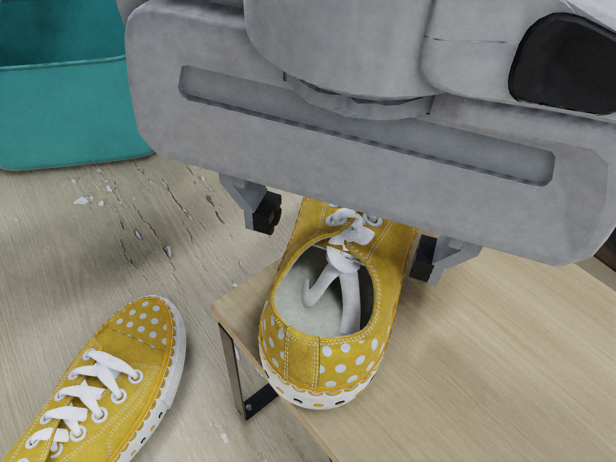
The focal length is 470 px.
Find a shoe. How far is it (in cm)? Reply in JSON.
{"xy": [120, 420], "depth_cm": 35.1}
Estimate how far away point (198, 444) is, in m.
0.380
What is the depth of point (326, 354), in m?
0.196
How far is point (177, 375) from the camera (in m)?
0.394
